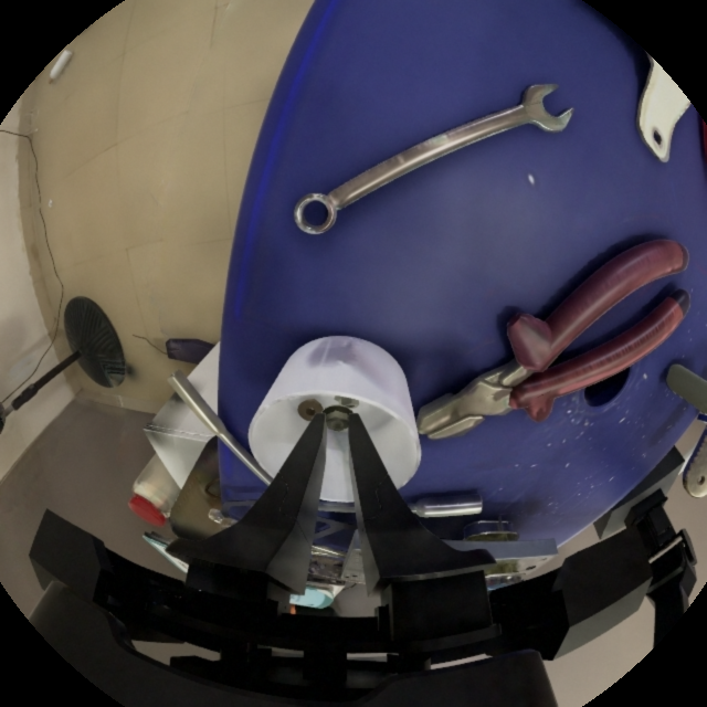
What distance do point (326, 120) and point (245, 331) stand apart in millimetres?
101

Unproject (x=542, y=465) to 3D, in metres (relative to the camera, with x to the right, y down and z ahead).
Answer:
(0.140, 0.083, 0.172)

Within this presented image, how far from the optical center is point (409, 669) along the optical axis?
0.120 feet

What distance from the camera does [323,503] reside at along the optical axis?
19.5cm

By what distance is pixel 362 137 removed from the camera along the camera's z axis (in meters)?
0.088

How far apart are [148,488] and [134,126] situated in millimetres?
1172

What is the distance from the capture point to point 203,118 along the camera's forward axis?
58.5 cm

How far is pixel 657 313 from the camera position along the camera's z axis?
0.097m

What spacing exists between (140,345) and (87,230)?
0.565 metres

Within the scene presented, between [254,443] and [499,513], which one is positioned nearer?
[254,443]

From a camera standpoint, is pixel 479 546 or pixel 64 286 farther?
pixel 64 286

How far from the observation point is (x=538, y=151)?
81mm

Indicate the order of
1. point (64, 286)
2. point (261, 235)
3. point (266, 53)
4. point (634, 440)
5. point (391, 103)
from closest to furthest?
point (391, 103) → point (261, 235) → point (634, 440) → point (266, 53) → point (64, 286)

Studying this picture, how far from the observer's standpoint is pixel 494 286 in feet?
0.371

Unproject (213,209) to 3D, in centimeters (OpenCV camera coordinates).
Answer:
(-42.6, -43.9, 73.8)

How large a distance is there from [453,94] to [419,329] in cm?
10.3

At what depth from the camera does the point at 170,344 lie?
951mm
